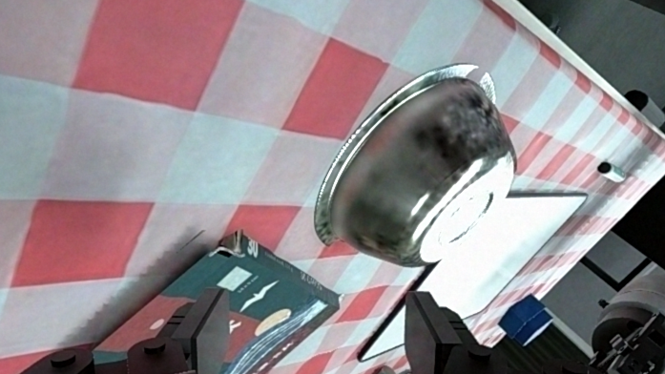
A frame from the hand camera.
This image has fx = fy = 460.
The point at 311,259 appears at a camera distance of 27.6 centimeters.
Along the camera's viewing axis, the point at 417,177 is 21.8 centimeters out.
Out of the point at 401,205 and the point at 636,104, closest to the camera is the point at 401,205.
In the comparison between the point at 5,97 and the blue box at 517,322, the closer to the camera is the point at 5,97.
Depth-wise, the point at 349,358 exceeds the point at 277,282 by 21.4 centimeters.
